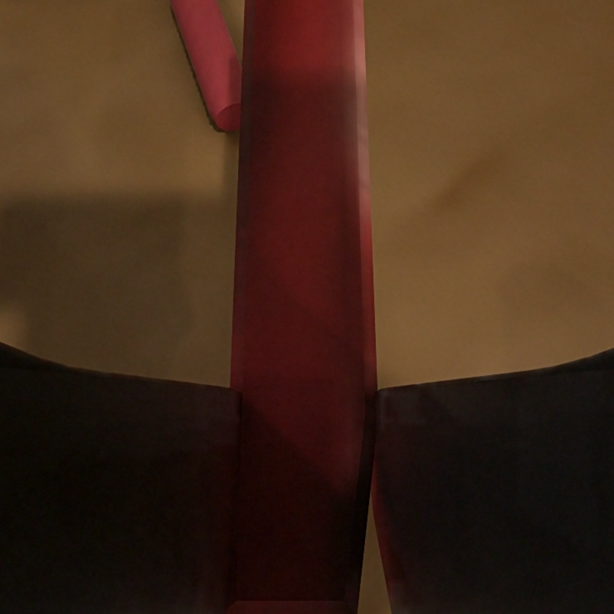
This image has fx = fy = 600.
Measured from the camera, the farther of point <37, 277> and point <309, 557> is point <37, 277>.
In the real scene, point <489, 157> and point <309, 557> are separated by 6 inches, point to point.
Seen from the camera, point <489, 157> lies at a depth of 7 inches.
